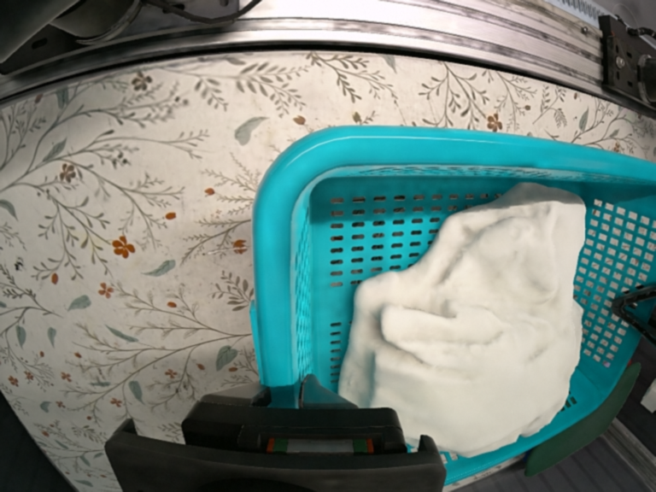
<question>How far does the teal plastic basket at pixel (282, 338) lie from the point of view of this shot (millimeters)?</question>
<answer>125 mm.</answer>
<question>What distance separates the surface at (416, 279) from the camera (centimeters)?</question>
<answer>23.7 cm.</answer>
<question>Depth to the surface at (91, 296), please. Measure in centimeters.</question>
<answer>24.3 cm.</answer>
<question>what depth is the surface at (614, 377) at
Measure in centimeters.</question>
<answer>24.5 cm.</answer>
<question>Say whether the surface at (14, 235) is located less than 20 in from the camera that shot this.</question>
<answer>Yes.</answer>
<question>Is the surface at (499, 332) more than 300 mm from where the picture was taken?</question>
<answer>No.</answer>
